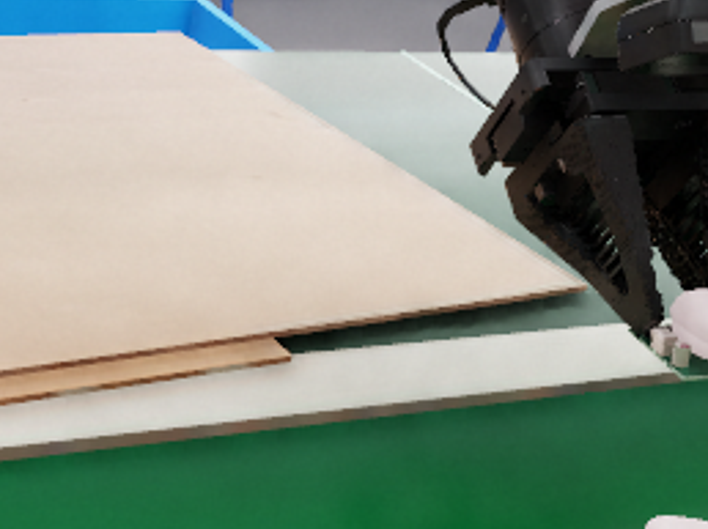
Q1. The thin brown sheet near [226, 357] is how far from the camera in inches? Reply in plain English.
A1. The camera sees the thin brown sheet near [226, 357] at a depth of 23.5 inches.

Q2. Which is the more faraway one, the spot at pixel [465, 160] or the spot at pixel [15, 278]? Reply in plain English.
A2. Of the spot at pixel [465, 160] and the spot at pixel [15, 278], the more distant from the viewpoint is the spot at pixel [465, 160].

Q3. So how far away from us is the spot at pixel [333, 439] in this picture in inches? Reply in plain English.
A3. The range from the camera to the spot at pixel [333, 439] is 22.6 inches.

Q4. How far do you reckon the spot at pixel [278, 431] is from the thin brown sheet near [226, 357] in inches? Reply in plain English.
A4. distance from the spot at pixel [278, 431] to the thin brown sheet near [226, 357] is roughly 1.7 inches

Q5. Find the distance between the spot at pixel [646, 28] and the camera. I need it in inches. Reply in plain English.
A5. In this image, the depth of the spot at pixel [646, 28] is roughly 20.7 inches.

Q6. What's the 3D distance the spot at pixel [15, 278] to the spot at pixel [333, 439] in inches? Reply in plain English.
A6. Measured point to point, the spot at pixel [15, 278] and the spot at pixel [333, 439] are 6.0 inches apart.

